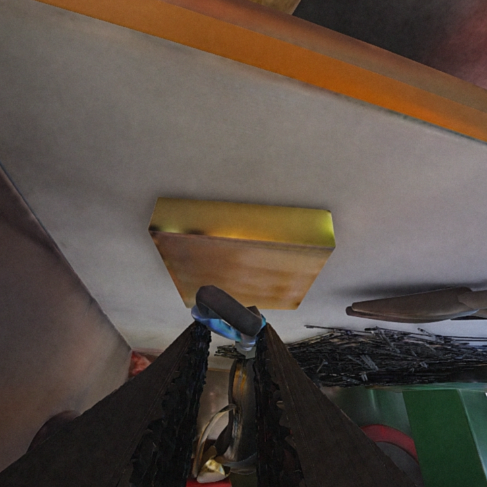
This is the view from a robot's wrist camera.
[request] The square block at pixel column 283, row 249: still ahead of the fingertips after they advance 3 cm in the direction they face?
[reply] No
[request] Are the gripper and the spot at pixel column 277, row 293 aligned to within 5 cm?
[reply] Yes
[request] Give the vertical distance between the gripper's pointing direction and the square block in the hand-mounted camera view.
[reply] Up 2.7 cm
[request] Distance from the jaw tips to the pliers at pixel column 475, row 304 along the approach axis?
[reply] About 4.6 cm
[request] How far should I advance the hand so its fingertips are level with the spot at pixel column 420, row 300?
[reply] About 5.0 cm
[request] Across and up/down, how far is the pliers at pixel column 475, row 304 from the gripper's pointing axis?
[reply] Right 13.1 cm and down 2.2 cm
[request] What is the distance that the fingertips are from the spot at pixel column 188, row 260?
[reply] About 3.5 cm
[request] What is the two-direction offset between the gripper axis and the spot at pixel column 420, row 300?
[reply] Right 10.3 cm and down 2.2 cm
